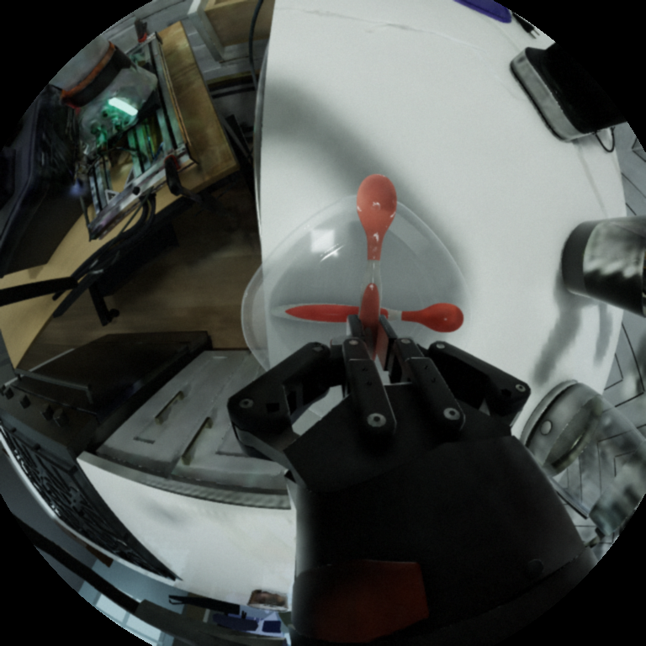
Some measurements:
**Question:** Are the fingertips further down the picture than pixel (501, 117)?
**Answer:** yes

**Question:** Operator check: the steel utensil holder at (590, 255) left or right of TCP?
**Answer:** right

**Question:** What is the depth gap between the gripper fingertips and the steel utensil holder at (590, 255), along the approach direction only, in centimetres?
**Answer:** 2.0

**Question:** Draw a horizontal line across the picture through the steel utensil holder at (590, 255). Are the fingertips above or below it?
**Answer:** below

